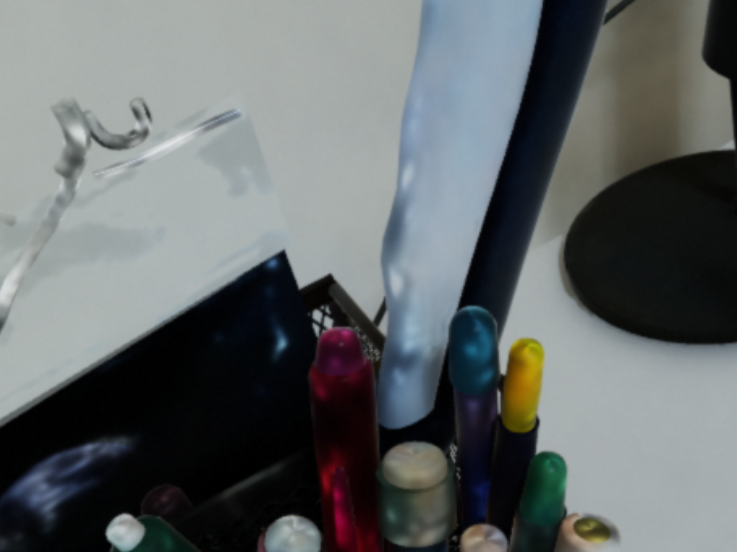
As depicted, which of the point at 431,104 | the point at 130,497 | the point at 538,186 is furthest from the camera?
the point at 130,497

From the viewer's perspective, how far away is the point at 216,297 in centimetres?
15.2

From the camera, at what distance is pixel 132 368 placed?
0.496 feet

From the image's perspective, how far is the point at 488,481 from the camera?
0.472 feet

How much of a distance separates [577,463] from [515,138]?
196 mm

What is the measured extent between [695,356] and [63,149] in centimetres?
25.9

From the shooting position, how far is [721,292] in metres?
0.33

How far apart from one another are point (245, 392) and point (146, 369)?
21mm

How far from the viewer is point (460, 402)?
13.2 centimetres

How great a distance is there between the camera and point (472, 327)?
0.12m

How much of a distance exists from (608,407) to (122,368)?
8.27 inches

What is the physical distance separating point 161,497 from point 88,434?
0.061 ft

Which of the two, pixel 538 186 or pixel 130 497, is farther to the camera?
pixel 130 497

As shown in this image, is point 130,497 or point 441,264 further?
point 130,497

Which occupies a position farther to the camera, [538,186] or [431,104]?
[538,186]

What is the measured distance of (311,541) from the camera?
0.432 ft

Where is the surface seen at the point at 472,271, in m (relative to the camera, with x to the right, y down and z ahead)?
(0.015, -0.001, 0.141)

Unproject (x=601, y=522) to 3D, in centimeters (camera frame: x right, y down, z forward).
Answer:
(3.3, 3.5, 13.4)

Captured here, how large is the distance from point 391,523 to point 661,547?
15.9 centimetres

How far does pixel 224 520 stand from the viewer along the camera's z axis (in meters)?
0.17

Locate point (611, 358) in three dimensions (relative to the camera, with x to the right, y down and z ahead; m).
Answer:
(0.087, 0.030, 0.338)

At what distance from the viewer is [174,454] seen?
0.17m

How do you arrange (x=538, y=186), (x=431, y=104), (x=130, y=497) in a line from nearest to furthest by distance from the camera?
(x=431, y=104)
(x=538, y=186)
(x=130, y=497)
